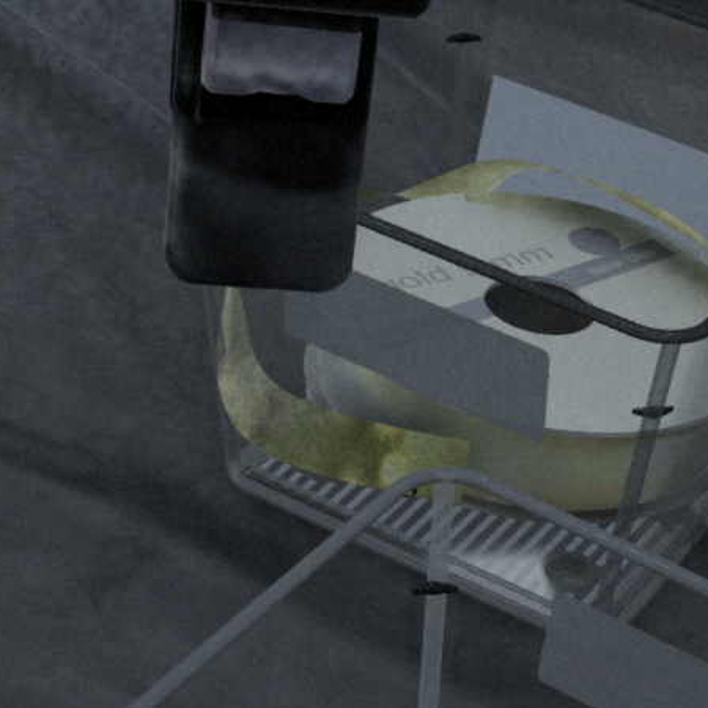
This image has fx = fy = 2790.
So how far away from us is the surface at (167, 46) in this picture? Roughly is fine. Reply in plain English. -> 0.65 m or so.
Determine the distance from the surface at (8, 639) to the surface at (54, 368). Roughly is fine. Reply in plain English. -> About 0.09 m apart.
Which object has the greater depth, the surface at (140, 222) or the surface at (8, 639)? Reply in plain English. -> That would be the surface at (140, 222).
